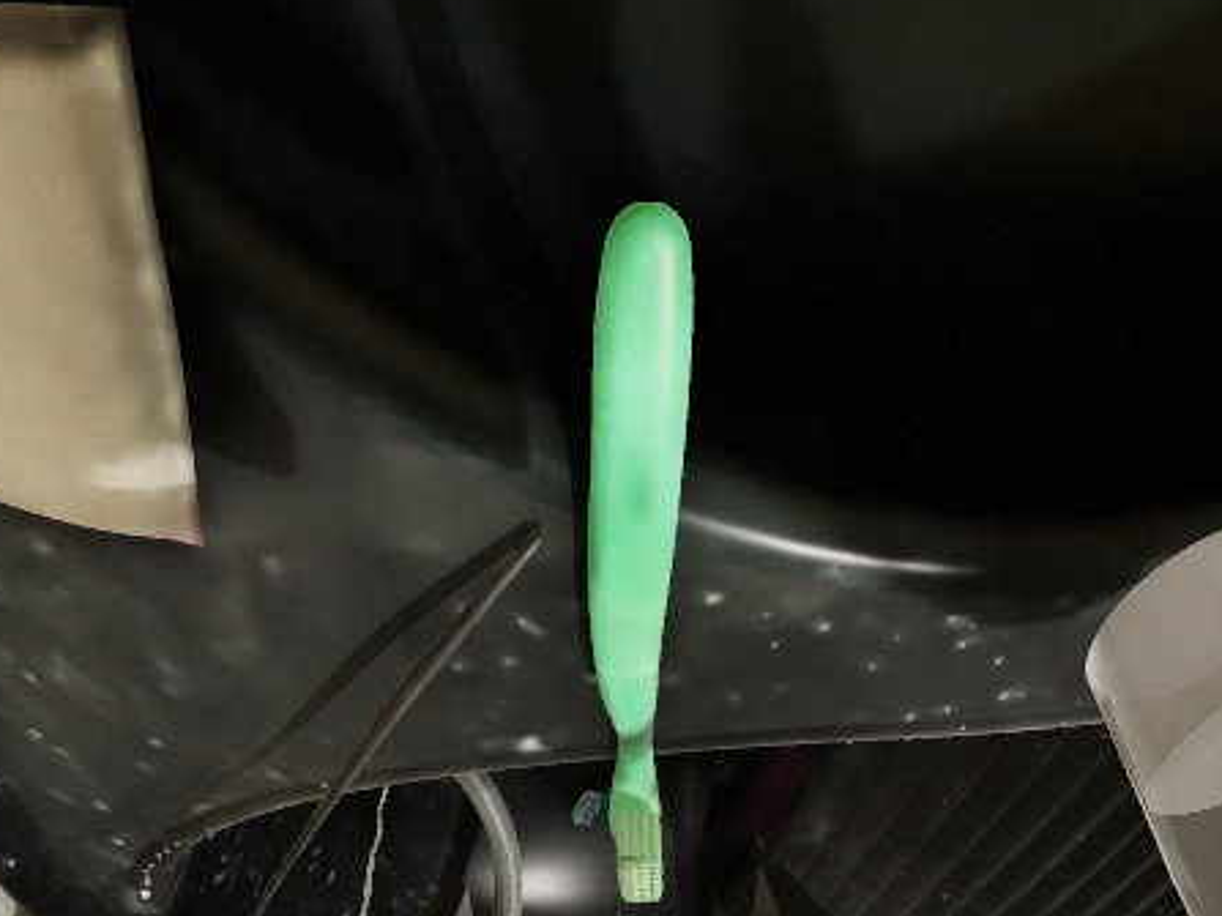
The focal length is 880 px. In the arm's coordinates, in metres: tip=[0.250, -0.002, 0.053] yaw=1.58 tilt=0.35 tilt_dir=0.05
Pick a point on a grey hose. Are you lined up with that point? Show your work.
Grey hose: at (493, 818)
Going straight down, the gripper lands at: (607, 588)
Offset right in the image ≈ -0.064 m
Offset up in the image ≈ -0.343 m
Image right, in the arm's axes = (cos(yaw), sin(yaw)) = (cos(1.58), sin(1.58)) = (-0.009, 1.000)
Image up, in the arm's axes = (-sin(yaw), cos(yaw)) = (-1.000, -0.009)
Move = offset right * image right + offset up * image up = -0.064 * (-0.009, 1.000) + (-0.343) * (-1.000, -0.009) = (0.344, -0.061) m
New position = tip + move = (0.250, -0.002) + (0.344, -0.061) = (0.594, -0.063) m
Distance to move = sqrt(0.344^2 + (-0.061)^2) = 0.349 m
Lined up (within 0.02 m)? 0.349 >= 0.02, so no
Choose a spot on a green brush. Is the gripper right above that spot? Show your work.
Green brush: at (643, 258)
Going straight down, the gripper lands at: (607, 588)
Offset right in the image ≈ 0.006 m
Offset up in the image ≈ 0.061 m
Image right, in the arm's axes = (cos(yaw), sin(yaw)) = (cos(1.58), sin(1.58)) = (-0.009, 1.000)
Image up, in the arm's axes = (-sin(yaw), cos(yaw)) = (-1.000, -0.009)
Move = offset right * image right + offset up * image up = 0.006 * (-0.009, 1.000) + 0.061 * (-1.000, -0.009) = (-0.061, 0.005) m
New position = tip + move = (0.250, -0.002) + (-0.061, 0.005) = (0.189, 0.003) m
Distance to move = sqrt((-0.061)^2 + 0.005^2) = 0.061 m
Lined up (within 0.02 m)? 0.061 >= 0.02, so no
